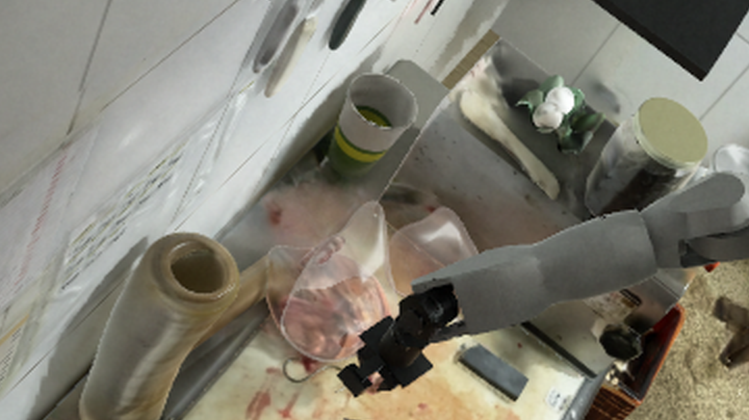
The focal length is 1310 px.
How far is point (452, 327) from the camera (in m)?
1.84
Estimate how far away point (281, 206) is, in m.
2.20
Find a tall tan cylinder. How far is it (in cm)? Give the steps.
Location: (196, 298)
Endpoints: (112, 311), (185, 356)
Size in pixels = √((185 - 112)² + (356 - 311)²) = 86 px
True size ≈ 10.8 cm
Depth = focal length · true size / size in pixels = 1310 · 10.8 / 86 = 164.5 cm
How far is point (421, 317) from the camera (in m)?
1.79
